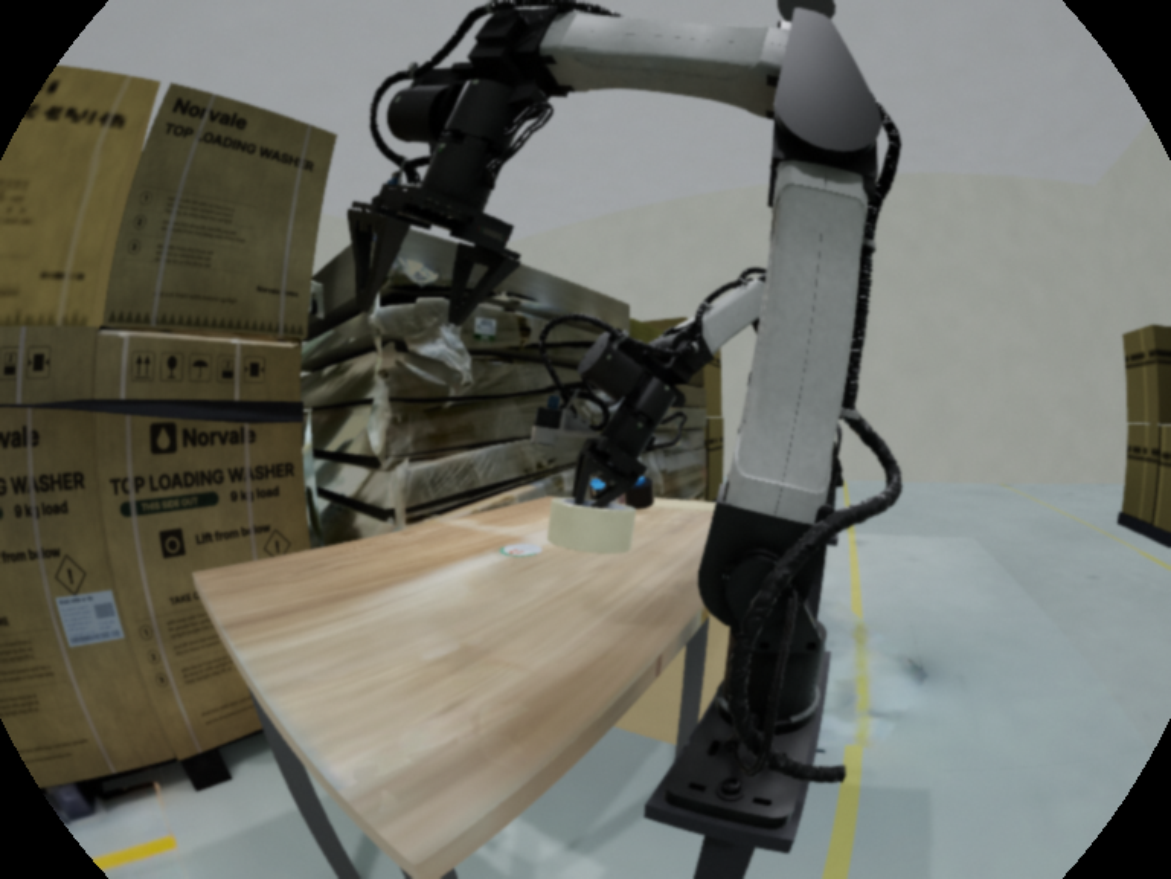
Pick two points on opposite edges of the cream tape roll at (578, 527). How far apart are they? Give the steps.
True span ≈ 9.6 cm
Edge pixels: (549, 521), (632, 531)
Apparent span = √((632 − 549)² + (531 − 521)²) = 84 px
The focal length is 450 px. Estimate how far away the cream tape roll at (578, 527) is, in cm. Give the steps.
Distance from the camera = focal length × true span / apparent span = 450 × 9.6 / 84 = 51.4 cm
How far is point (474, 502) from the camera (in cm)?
136.1
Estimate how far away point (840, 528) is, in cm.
17.5
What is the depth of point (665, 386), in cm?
55.4
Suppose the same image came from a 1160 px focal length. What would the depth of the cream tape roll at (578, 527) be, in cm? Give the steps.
Distance from the camera = focal length × true span / apparent span = 1160 × 9.6 / 84 = 132.6 cm
